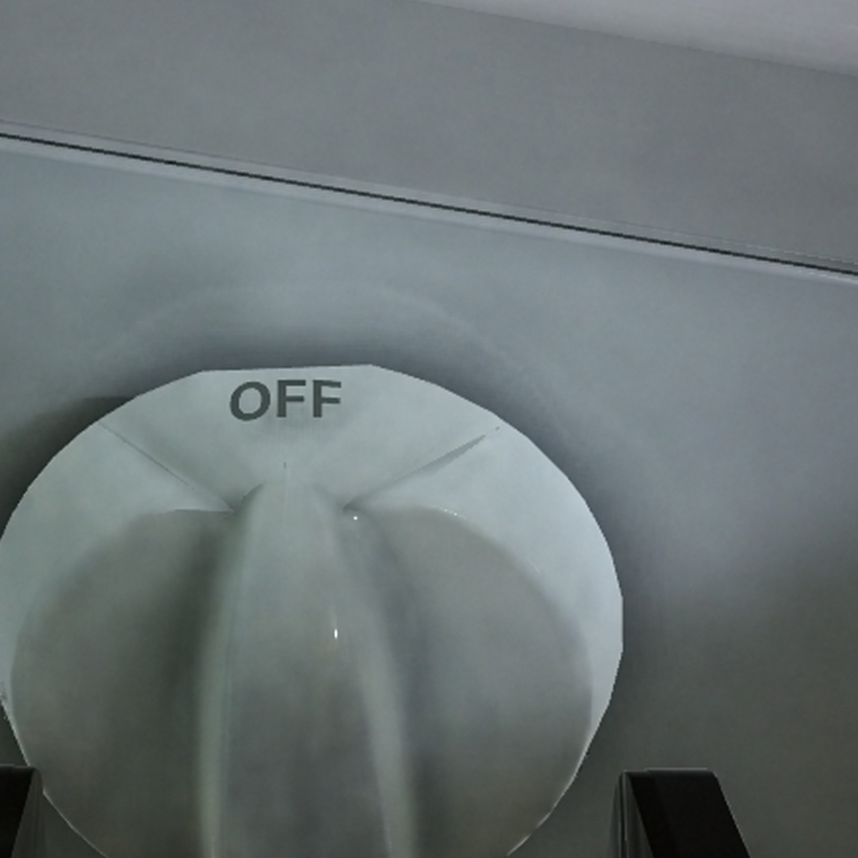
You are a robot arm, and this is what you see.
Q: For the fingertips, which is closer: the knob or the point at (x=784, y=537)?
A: the knob
